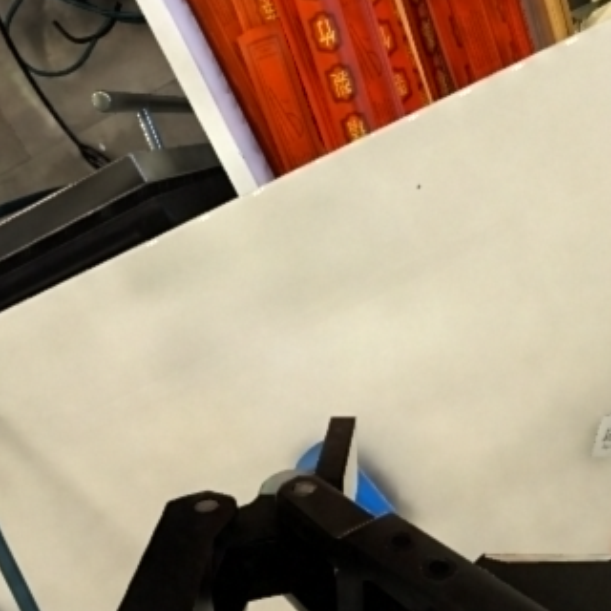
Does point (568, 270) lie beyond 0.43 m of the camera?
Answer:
no
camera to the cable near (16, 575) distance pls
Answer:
The cable near (16, 575) sits about 32.6 cm away.
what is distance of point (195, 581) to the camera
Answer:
Estimated at 8.8 cm.
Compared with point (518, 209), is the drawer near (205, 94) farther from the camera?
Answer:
yes
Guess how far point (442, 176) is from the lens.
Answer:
It's 27.5 cm away.
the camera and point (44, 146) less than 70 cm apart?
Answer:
no
